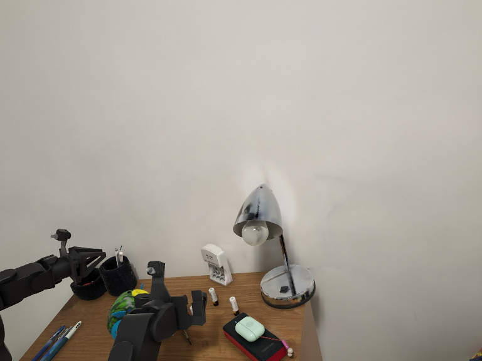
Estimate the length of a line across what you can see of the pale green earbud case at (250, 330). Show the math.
Actual span ≈ 5.9 cm
Opposite edges: (239, 321), (260, 337)
Span in pixels = √((260 − 239)² + (337 − 321)²) = 26 px
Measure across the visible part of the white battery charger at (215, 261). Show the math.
Actual span ≈ 11.8 cm
Opposite edges: (210, 243), (222, 285)
Span in pixels = √((222 − 210)² + (285 − 243)²) = 44 px
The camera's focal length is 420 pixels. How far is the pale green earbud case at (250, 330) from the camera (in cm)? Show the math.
Depth = focal length × actual span ÷ span in pixels = 420 × 5.9 ÷ 26 = 95.3 cm
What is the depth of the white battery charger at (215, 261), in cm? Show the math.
Depth = focal length × actual span ÷ span in pixels = 420 × 11.8 ÷ 44 = 112.6 cm
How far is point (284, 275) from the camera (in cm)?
106.5
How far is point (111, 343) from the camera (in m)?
1.03
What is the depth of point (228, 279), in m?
1.14
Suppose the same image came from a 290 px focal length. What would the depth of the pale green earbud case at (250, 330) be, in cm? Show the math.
Depth = focal length × actual span ÷ span in pixels = 290 × 5.9 ÷ 26 = 65.8 cm
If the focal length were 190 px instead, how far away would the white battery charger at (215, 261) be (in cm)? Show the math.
Depth = focal length × actual span ÷ span in pixels = 190 × 11.8 ÷ 44 = 51.0 cm
